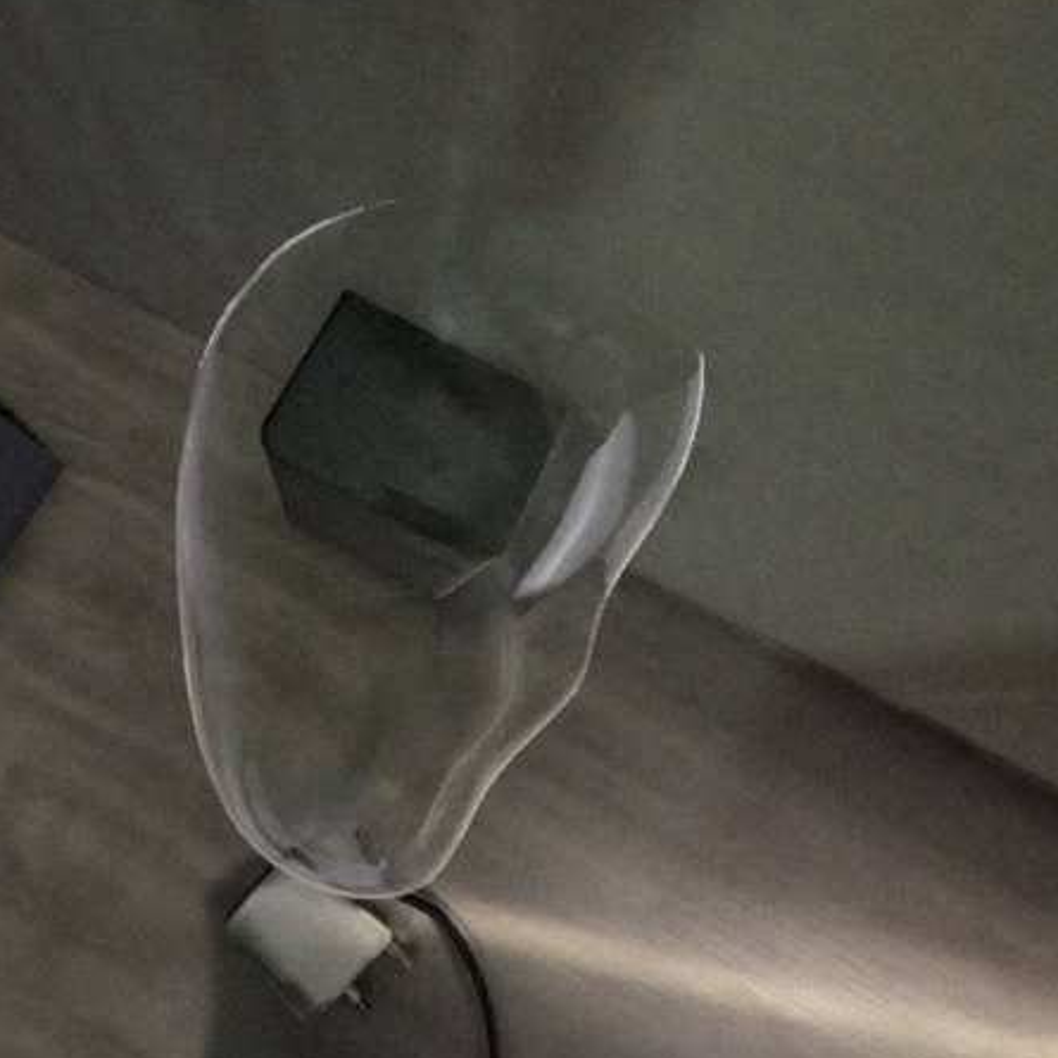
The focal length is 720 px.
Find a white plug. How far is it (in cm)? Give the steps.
Location: (334, 940)
Edges: (255, 879), (355, 979)
Span in pixels = sqrt((355 - 255)**2 + (979 - 879)**2) = 141 px
Real span ~ 5.3 cm
Distance from the camera = focal length * real span / span in pixels = 720 * 5.3 / 141 = 27.1 cm
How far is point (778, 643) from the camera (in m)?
0.362
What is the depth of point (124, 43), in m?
0.191
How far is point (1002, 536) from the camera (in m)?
0.195
